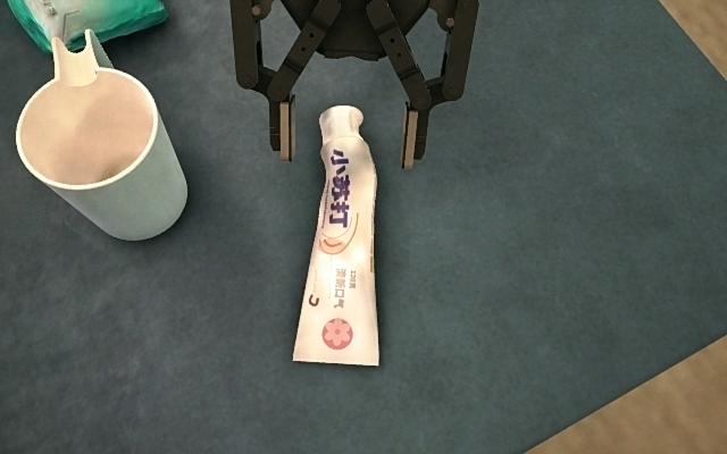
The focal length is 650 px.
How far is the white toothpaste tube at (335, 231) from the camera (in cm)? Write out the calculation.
Actual span ~ 15.1 cm
Endpoints: (335, 138), (335, 362)
Span in the image = 362 - 138 = 224 px
Distance = focal length * actual span / span in the image = 650 * 15.1 / 224 = 43.8 cm
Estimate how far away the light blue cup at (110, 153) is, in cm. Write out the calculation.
Actual span ~ 11.6 cm
Endpoints: (45, 84), (174, 221)
Span in the image = sqrt((174 - 45)**2 + (221 - 84)**2) = 188 px
Distance = focal length * actual span / span in the image = 650 * 11.6 / 188 = 40.1 cm
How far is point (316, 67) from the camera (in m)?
0.509
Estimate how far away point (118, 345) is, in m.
0.428
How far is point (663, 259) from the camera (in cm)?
45.7
